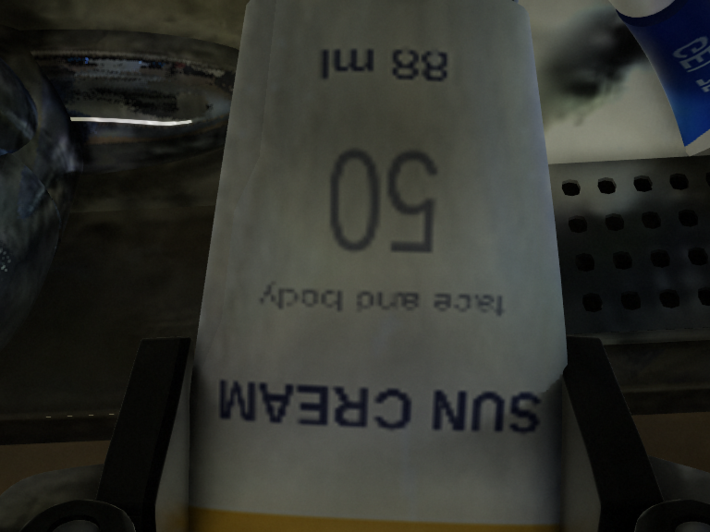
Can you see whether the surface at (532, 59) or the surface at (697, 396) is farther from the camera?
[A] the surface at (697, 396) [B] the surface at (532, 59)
[A] the surface at (697, 396)
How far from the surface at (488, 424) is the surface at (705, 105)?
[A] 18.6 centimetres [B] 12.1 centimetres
[A] 18.6 centimetres
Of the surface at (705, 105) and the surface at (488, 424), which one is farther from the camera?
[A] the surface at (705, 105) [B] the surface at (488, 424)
[A] the surface at (705, 105)
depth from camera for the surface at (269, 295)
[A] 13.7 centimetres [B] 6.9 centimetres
[A] 13.7 centimetres
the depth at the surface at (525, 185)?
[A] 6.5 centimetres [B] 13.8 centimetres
[B] 13.8 centimetres
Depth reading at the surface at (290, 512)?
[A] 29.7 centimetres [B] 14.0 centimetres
[B] 14.0 centimetres
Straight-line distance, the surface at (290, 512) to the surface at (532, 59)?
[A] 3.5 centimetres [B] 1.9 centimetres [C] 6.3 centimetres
[C] 6.3 centimetres
